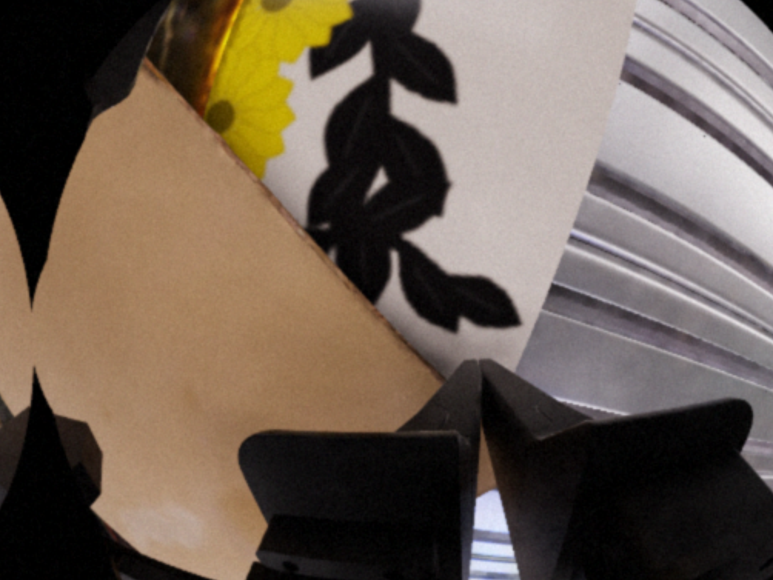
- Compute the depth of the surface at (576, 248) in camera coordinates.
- 10.7 cm.
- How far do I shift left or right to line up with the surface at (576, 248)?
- 3.1 cm to the right.
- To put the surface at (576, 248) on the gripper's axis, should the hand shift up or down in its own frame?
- Up.
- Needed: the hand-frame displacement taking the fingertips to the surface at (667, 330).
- 8.0 cm to the right, 0.8 cm up, 1.8 cm forward.
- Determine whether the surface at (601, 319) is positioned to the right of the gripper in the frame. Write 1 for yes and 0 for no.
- 1
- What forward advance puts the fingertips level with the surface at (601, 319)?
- 1.7 cm.
